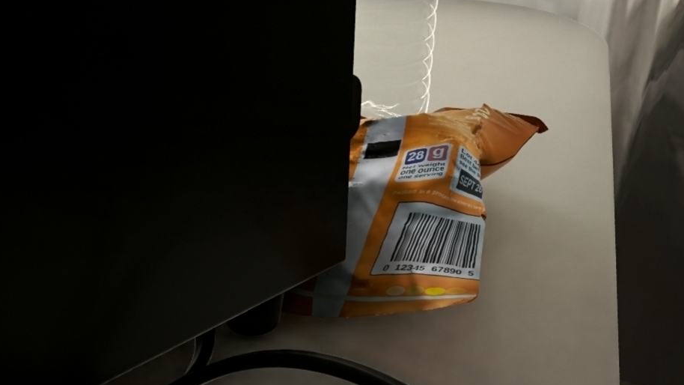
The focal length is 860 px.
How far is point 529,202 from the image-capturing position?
1.142 feet

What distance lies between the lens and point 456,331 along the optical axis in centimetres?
27.1

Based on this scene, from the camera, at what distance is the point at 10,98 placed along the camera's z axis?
165 millimetres

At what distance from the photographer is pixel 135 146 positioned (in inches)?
7.45

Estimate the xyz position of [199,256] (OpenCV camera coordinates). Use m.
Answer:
(-0.036, 0.016, 0.215)

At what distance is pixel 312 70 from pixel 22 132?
3.06 inches

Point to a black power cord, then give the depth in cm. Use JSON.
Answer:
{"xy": [263, 358], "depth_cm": 19.7}

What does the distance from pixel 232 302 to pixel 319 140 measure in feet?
0.162

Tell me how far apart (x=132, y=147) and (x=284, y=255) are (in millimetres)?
64

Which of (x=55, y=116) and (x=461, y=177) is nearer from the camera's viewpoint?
(x=55, y=116)

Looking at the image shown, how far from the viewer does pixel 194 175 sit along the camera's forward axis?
0.671ft

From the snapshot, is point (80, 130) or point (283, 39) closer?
point (80, 130)

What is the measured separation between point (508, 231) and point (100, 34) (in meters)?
0.196

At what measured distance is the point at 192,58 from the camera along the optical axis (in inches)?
7.55

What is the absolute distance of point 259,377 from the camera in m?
0.248

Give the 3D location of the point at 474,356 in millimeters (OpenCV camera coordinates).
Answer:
(40, 50, 260)

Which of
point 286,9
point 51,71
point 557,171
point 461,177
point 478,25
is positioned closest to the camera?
point 51,71

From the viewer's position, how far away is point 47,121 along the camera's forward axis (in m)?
0.172
